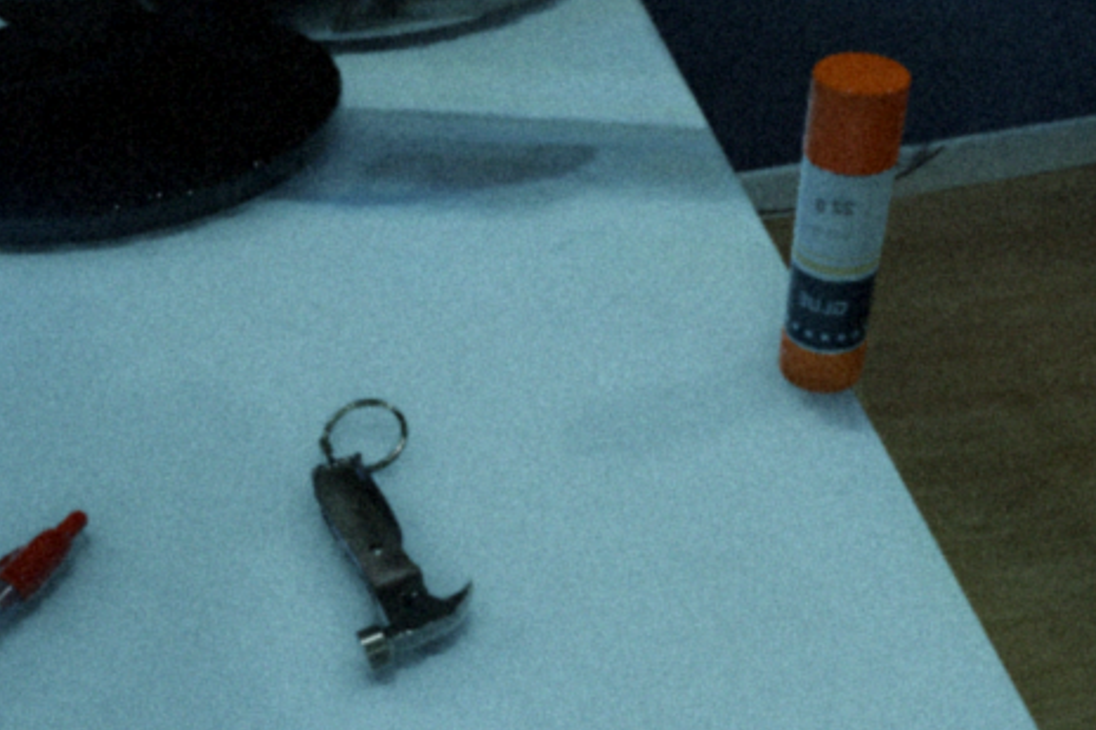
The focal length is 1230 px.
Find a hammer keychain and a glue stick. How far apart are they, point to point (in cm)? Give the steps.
Hammer keychain: pixel (348, 478), depth: about 33.9 cm
Glue stick: pixel (856, 213), depth: about 34.8 cm
Difference across the image: about 16.0 cm
Depth difference = 34.8 - 33.9 = 0.9 cm
Straight-line distance = sqrt(difference across the image^2 + depth difference^2) = sqrt(16.0^2 + 0.9^2) = 16.0 cm
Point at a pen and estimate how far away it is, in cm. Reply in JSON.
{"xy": [5, 575], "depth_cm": 31.4}
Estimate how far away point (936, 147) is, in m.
1.88
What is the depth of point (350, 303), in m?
0.43
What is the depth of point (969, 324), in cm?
165.6
